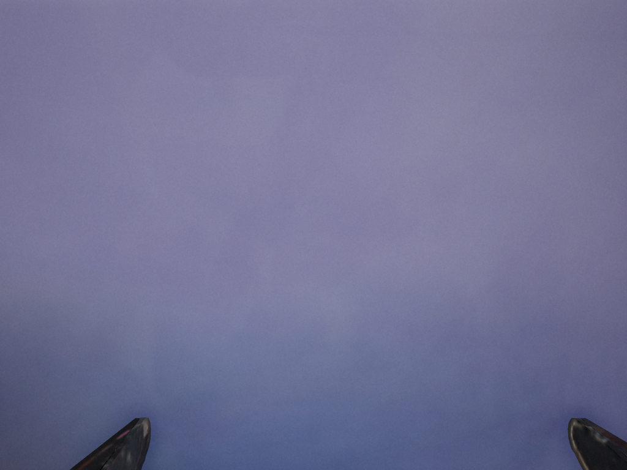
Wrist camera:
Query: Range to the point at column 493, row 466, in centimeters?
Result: 14.3 cm, roughly.
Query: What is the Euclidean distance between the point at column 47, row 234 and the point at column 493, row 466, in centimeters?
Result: 12.3 cm or so.
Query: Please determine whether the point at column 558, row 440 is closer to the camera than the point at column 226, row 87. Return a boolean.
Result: False
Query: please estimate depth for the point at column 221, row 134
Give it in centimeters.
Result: 10.5 cm.
